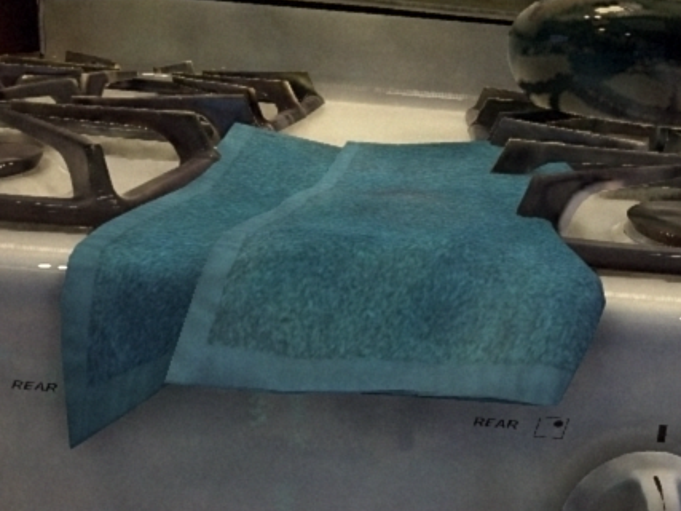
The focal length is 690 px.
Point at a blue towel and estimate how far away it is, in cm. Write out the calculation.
Position in the image: (188, 302)
Endpoints: (62, 294), (569, 248)
Span in pixels = sqrt((569 - 62)^2 + (294 - 248)^2) = 509 px
Real span ≈ 16.3 cm
Distance from the camera = focal length * real span / span in pixels = 690 * 16.3 / 509 = 22.1 cm
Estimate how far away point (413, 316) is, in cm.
19.9
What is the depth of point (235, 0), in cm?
71.4
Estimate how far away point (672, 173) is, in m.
0.328
